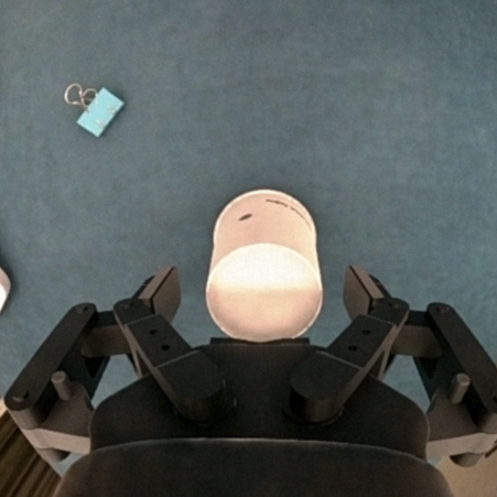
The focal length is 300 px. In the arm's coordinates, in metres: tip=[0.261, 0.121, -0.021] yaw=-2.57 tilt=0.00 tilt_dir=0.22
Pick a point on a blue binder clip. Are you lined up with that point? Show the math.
Blue binder clip: at (109, 100)
Where the gripper would land: (262, 240)
Error right in the image ~ -0.107 m
Error up in the image ~ 0.108 m
Image right, in the arm's axes = (cos(yaw), sin(yaw)) = (cos(-2.57), sin(-2.57)) = (-0.841, -0.541)
Image up, in the arm's axes = (-sin(yaw), cos(yaw)) = (0.541, -0.841)
Move = error right * image right + error up * image up = -0.107 * (-0.841, -0.541) + 0.108 * (0.541, -0.841) = (0.148, -0.033) m
New position = tip + move = (0.261, 0.121) + (0.148, -0.033) = (0.409, 0.088) m
Distance to move = sqrt(0.148**2 + (-0.033)**2) = 0.152 m
Lined up (within 0.02 m)? 0.152 >= 0.02, so no
